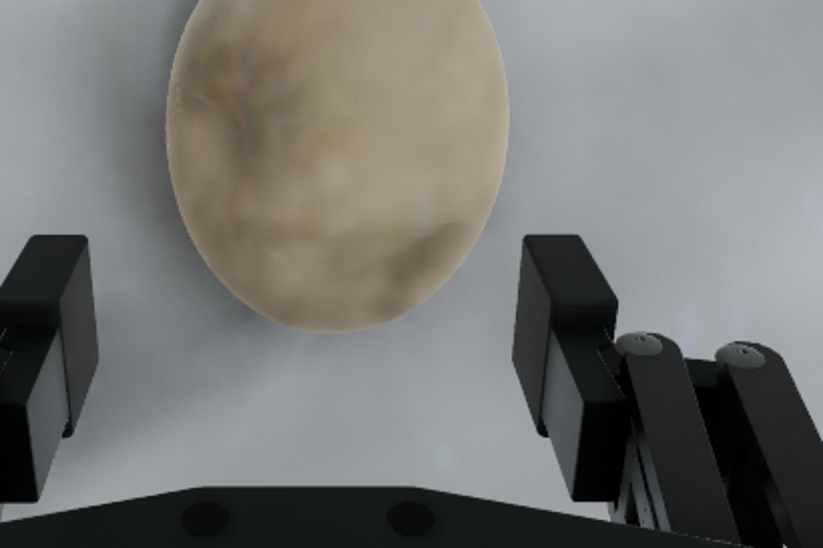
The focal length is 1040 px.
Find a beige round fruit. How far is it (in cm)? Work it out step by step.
Position in the image: (394, 157)
Endpoints: (166, 124), (509, 124)
Apparent size = 509 - 166 = 343 px
True size: about 5.0 cm
Distance from the camera = focal length * true size / apparent size = 1040 * 5.0 / 343 = 15.2 cm
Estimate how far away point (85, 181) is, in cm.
18.8
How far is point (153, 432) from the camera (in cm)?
18.8
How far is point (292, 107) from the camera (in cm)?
14.0
